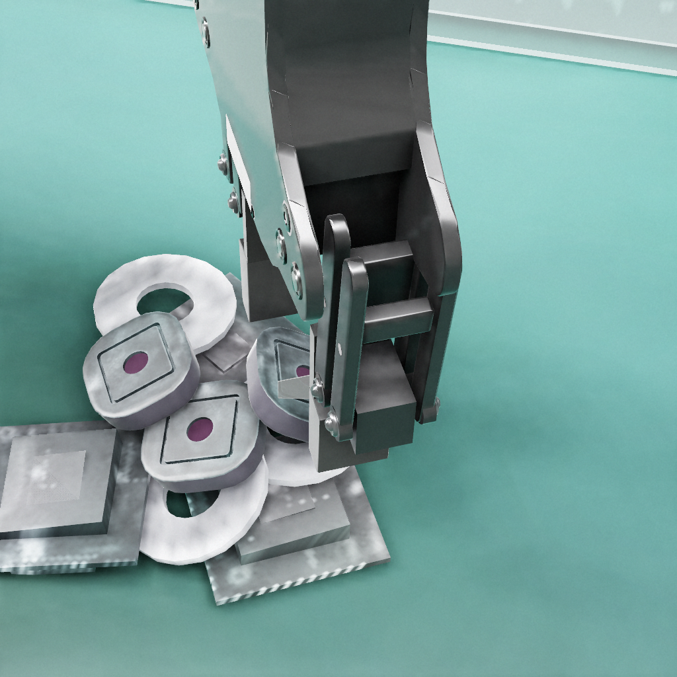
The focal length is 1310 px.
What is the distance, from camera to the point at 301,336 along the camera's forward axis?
291 mm

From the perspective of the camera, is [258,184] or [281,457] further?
[281,457]

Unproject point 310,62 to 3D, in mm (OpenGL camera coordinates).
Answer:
(-4, 41, -195)

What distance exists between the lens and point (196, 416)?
0.931 ft

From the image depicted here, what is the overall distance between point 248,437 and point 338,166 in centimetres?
8.8

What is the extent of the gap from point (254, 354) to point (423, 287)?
0.067 m

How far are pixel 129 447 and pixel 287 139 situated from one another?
4.46 inches

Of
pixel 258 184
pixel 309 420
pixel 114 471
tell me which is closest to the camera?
pixel 258 184

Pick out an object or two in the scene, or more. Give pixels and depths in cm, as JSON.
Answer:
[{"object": "flat ring", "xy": [219, 297], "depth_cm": 31.6}]

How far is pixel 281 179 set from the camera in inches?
7.86

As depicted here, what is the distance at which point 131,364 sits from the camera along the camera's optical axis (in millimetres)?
289

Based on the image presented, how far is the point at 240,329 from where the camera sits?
0.314 meters

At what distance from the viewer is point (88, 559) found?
0.892ft

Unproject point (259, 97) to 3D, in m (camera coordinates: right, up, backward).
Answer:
(-0.012, 0.038, -0.205)

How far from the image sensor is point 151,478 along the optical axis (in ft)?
0.945

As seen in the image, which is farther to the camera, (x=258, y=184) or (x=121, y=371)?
(x=121, y=371)

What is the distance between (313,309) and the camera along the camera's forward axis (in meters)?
0.200
